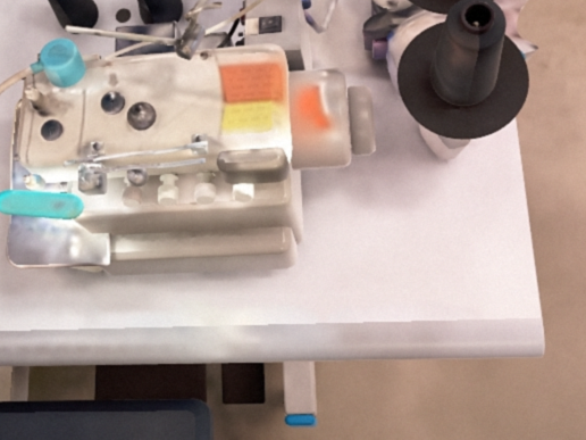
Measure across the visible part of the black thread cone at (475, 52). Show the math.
True size ≈ 5.6 cm
Edges: (438, 41), (499, 60)
Size in the image = √((499 − 438)² + (60 − 41)²) = 64 px
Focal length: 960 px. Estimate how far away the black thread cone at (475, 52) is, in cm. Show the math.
Distance from the camera = focal length × true size / size in the image = 960 × 5.6 / 64 = 84.0 cm
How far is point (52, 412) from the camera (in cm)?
142.6
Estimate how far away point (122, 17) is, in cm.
132.6
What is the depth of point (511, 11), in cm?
110.8
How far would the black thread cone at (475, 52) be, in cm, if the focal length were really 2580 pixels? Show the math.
Distance from the camera = focal length × true size / size in the image = 2580 × 5.6 / 64 = 225.7 cm
